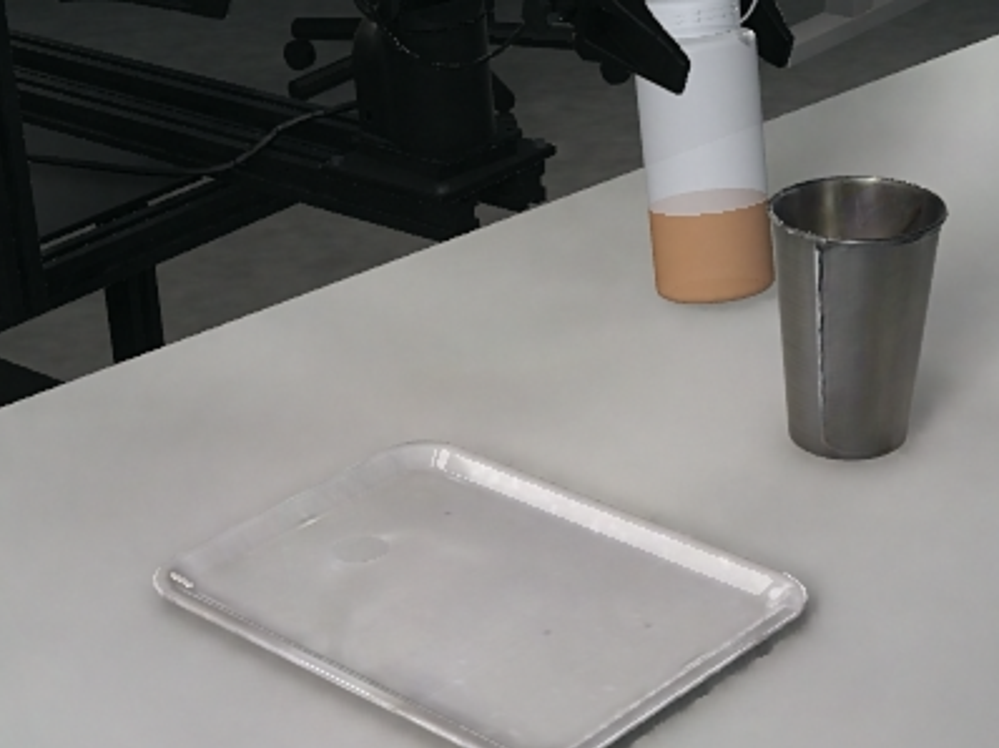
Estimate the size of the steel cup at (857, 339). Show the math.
Actual size ≈ 14.3 cm
Endpoints: (857, 175), (857, 459)
Apparent size = 459 - 175 = 284 px
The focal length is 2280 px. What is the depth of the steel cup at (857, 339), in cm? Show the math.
Distance = focal length * actual size / apparent size = 2280 * 14.3 / 284 = 114.8 cm
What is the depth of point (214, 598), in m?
1.046
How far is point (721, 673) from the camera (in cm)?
98.2
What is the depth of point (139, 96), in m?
1.800
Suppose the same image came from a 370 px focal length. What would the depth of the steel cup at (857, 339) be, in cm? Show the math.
Distance = focal length * actual size / apparent size = 370 * 14.3 / 284 = 18.6 cm
